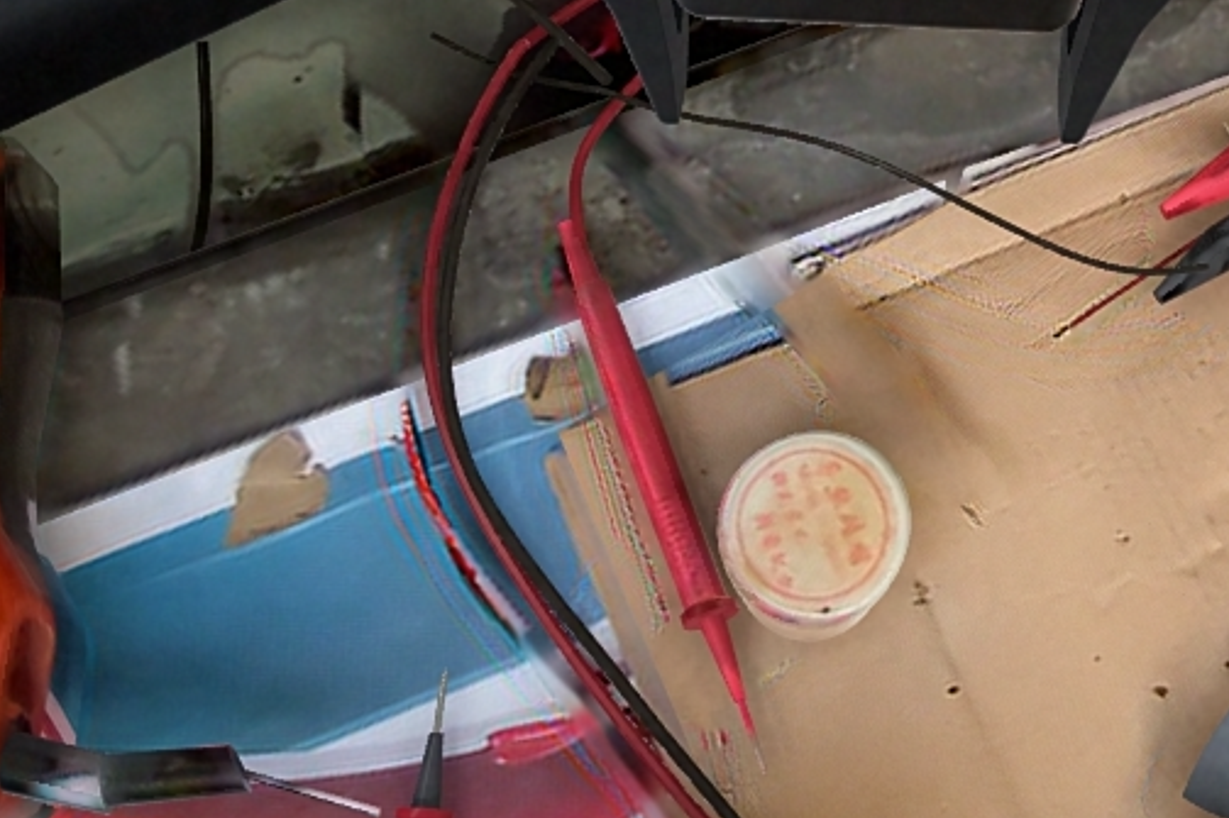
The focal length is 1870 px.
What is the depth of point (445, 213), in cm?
49.7
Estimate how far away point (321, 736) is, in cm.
44.6
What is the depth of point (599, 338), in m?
0.475
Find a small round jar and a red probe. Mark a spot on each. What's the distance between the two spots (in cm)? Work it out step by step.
Small round jar: at (824, 560), depth ≈ 41.9 cm
Red probe: at (665, 511), depth ≈ 45.2 cm
Difference in the image plane ≈ 3.9 cm
Depth difference = 45.2 − 41.9 = 3.3 cm
Straight-line distance = √(difference in the image plane² + depth difference²) = √(3.9² + 3.3²) = 5.1 cm
